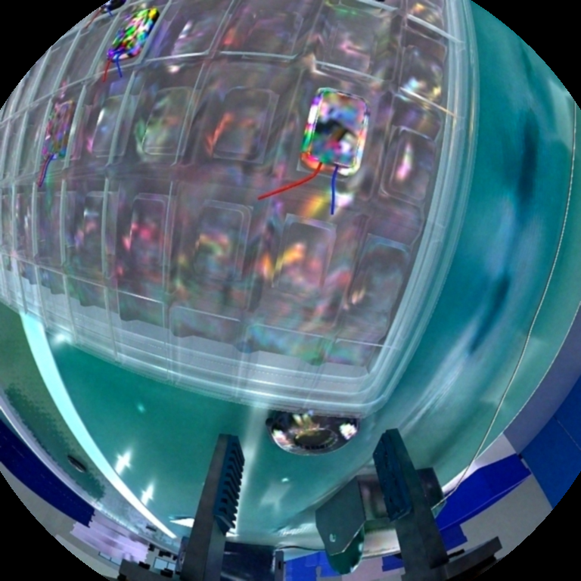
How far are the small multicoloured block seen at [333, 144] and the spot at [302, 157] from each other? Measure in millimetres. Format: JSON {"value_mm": 8}
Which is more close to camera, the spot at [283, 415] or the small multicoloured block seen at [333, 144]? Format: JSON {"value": "small multicoloured block seen at [333, 144]"}
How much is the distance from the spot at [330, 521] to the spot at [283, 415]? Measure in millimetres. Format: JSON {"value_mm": 160}
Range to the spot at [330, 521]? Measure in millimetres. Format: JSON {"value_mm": 137}
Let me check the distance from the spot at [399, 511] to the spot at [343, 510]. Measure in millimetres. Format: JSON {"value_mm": 118}
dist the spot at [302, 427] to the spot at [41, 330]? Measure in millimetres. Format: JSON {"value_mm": 186}
